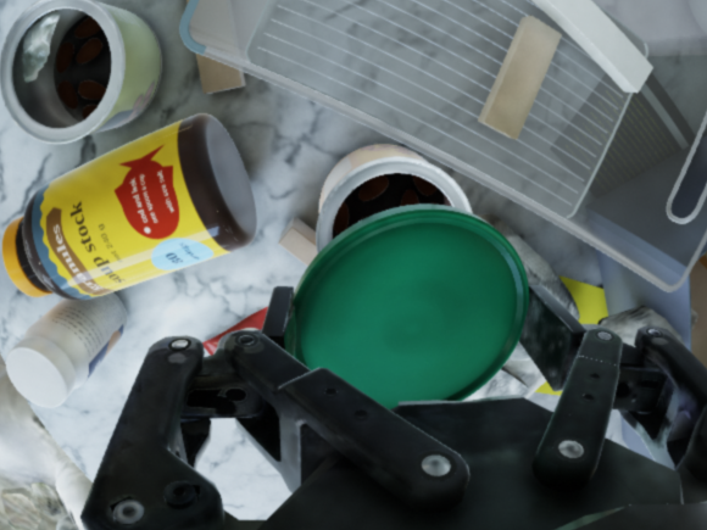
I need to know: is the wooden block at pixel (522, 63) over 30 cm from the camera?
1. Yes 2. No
2
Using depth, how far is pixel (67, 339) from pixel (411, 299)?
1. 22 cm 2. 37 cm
1
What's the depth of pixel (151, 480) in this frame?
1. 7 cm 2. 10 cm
1
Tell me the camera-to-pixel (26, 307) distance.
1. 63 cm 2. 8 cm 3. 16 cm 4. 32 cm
4
